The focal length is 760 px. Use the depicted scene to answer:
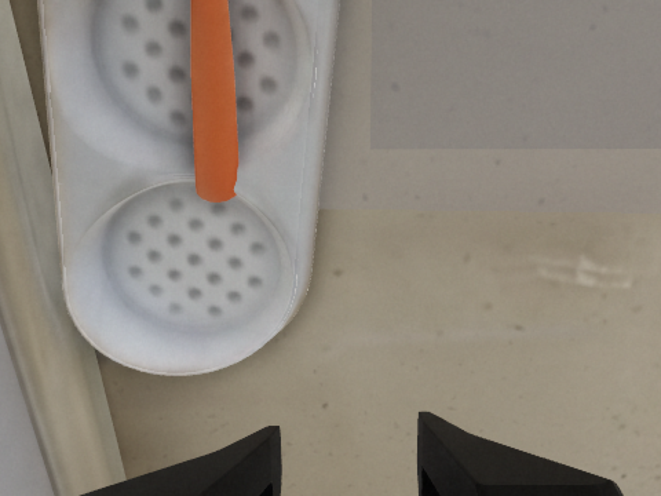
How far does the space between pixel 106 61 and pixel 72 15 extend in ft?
0.082

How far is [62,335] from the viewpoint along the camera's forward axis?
0.335 m

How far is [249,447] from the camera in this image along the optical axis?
0.143 metres

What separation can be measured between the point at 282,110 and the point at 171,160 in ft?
0.157

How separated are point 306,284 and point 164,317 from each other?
0.066 meters

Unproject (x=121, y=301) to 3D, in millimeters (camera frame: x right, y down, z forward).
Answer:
(-91, 23, 338)

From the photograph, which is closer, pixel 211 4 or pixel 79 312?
pixel 211 4

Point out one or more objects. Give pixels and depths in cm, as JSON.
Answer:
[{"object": "orange spoon", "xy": [219, 164], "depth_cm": 29.6}]

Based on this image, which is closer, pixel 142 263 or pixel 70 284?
pixel 70 284

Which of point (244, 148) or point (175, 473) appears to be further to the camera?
point (244, 148)

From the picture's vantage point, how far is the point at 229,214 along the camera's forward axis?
318mm

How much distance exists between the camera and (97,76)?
0.944 feet

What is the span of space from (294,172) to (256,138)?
20 mm

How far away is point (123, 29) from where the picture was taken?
0.281m

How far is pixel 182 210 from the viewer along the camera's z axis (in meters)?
0.318

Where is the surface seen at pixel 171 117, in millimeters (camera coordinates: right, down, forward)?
(-62, -50, 298)

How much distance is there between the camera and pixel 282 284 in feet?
1.085

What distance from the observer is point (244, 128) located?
299 millimetres
